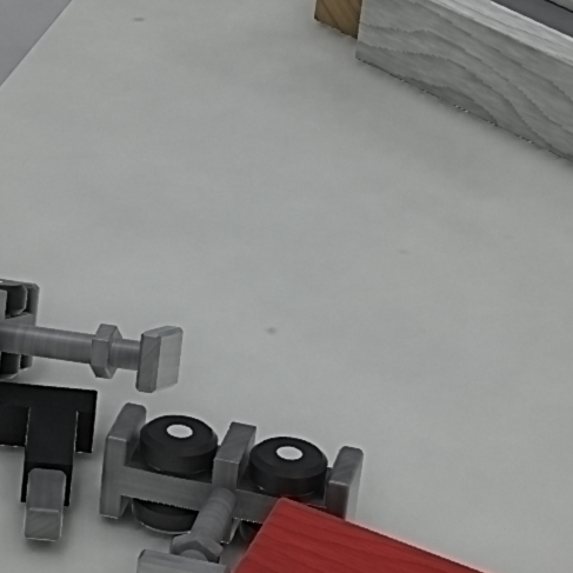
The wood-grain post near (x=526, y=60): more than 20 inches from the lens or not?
Yes
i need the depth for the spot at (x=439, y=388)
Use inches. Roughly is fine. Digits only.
25
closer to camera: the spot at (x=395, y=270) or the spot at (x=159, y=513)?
spot at (x=159, y=513)
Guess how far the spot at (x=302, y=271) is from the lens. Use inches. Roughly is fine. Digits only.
26
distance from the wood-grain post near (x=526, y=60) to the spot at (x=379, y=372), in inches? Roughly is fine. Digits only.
4
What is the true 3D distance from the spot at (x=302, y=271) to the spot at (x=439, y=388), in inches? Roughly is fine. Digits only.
2
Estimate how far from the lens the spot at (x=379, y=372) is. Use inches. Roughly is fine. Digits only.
25
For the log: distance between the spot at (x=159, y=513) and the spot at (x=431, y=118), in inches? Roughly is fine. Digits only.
7
